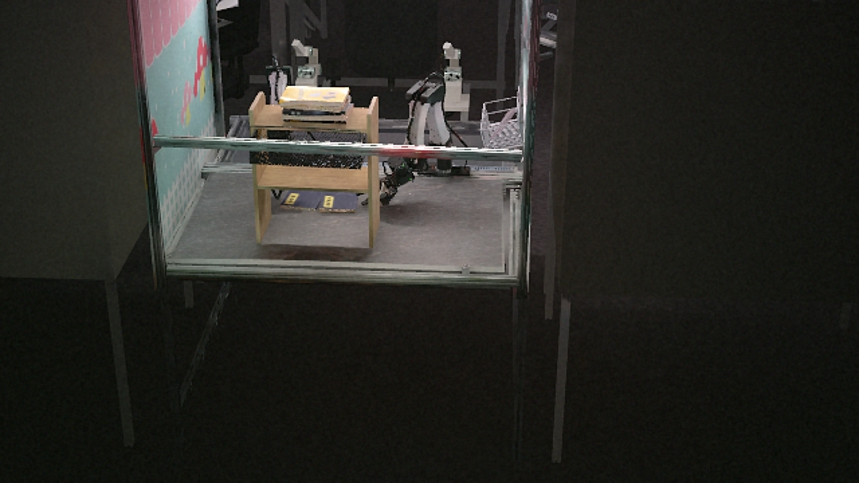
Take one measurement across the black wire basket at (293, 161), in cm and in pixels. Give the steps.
True size ~ 36.1 cm
Edges: (249, 156), (362, 162)
Apparent size = sqrt((362 - 249)**2 + (162 - 156)**2) = 113 px
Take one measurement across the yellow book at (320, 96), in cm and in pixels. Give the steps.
True size ~ 21.5 cm
Edges: (281, 96), (347, 97)
Apparent size = sqrt((347 - 281)**2 + (97 - 96)**2) = 66 px
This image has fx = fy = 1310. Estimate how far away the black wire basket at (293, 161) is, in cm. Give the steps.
Depth = focal length * true size / apparent size = 1310 * 36.1 / 113 = 418.5 cm
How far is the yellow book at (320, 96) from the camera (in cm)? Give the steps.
Depth = focal length * true size / apparent size = 1310 * 21.5 / 66 = 426.7 cm
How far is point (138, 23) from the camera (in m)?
3.988
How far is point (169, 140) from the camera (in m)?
4.159
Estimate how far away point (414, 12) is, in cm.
644.9
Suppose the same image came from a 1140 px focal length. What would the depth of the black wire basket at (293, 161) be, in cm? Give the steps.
Depth = focal length * true size / apparent size = 1140 * 36.1 / 113 = 364.2 cm
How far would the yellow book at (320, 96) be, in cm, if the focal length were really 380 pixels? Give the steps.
Depth = focal length * true size / apparent size = 380 * 21.5 / 66 = 123.8 cm
